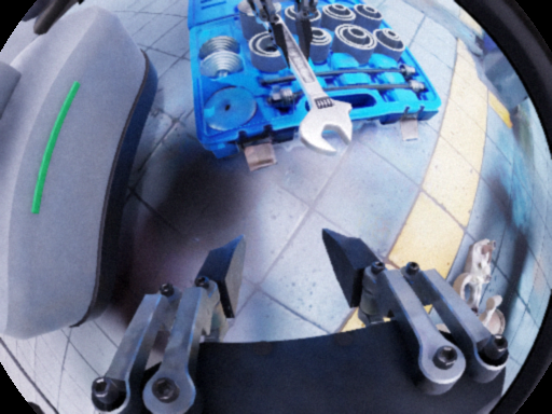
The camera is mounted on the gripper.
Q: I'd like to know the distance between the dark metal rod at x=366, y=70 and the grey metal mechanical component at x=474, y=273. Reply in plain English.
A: Somewhere around 45.9 centimetres.
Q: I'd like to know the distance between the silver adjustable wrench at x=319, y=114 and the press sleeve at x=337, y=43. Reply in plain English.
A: Somewhere around 27.9 centimetres.
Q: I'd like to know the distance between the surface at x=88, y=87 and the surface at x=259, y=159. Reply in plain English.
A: Somewhere around 28.2 centimetres.
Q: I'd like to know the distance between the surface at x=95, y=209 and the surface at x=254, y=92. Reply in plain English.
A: Somewhere around 30.9 centimetres.
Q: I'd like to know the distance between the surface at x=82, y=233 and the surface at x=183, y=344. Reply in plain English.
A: Somewhere around 29.1 centimetres.
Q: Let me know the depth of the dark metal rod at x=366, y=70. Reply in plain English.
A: The dark metal rod at x=366, y=70 sits about 34.6 centimetres away.
